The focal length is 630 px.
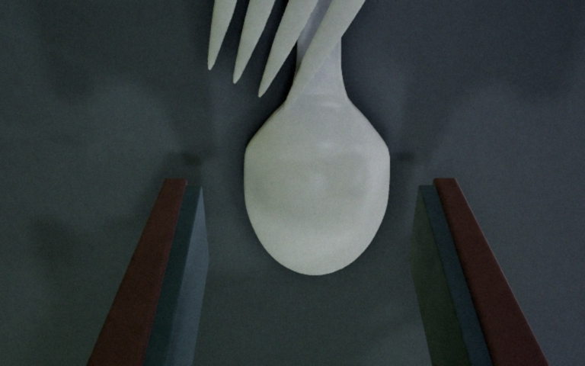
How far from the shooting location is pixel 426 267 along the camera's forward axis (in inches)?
4.50

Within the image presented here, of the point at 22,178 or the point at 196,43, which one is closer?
the point at 196,43

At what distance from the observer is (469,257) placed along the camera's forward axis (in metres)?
0.103

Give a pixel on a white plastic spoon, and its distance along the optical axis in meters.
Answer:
(298, 206), 0.139 meters

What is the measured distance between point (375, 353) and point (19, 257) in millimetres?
105

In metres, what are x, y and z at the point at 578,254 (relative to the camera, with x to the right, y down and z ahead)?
(0.075, 0.019, 0.166)

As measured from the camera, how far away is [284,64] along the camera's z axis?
0.436 feet

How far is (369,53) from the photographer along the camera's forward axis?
0.431 feet

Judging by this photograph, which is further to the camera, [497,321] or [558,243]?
[558,243]

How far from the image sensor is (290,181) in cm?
13.6

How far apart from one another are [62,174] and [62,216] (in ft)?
0.045

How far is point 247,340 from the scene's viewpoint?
188mm

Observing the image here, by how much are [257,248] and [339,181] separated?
3.9 cm

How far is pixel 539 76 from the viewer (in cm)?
13.4

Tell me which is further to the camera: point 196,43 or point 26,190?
point 26,190

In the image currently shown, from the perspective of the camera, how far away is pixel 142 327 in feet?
0.296

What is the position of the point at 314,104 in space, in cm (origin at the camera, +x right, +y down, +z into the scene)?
(0.5, -1.7, 13.3)
